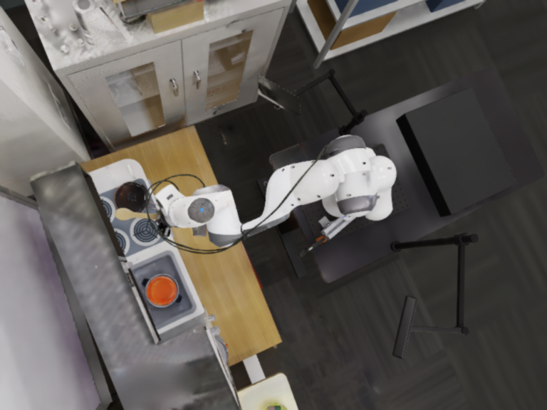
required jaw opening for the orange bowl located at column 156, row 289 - 0.11 m
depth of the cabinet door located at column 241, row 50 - 1.94 m
